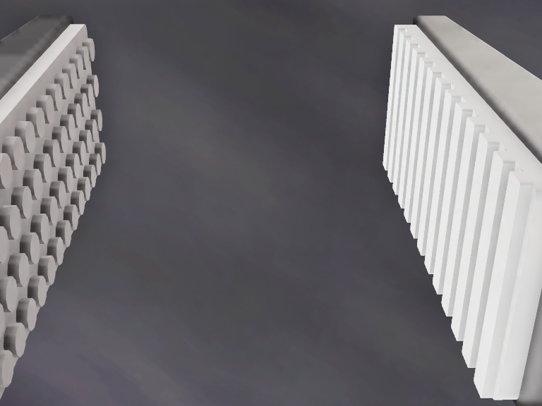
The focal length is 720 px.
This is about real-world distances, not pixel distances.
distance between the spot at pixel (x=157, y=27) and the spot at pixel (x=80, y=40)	5 cm
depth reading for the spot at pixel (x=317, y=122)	15 cm
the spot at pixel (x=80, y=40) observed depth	10 cm
